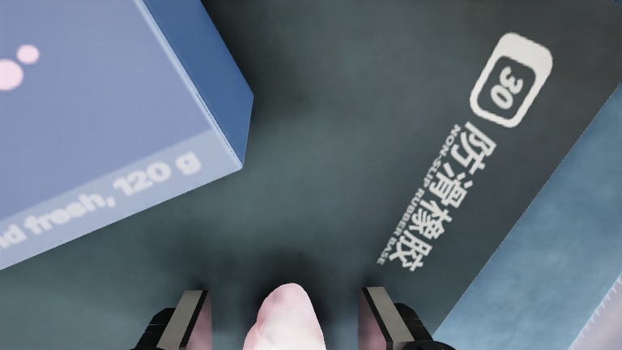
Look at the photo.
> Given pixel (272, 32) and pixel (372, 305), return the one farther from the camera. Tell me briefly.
Pixel (372, 305), I'd say.
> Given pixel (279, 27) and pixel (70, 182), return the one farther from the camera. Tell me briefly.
Pixel (279, 27), I'd say.
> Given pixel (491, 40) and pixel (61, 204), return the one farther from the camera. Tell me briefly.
Pixel (491, 40), I'd say.
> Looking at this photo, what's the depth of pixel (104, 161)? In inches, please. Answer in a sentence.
It's roughly 3 inches from the lens.
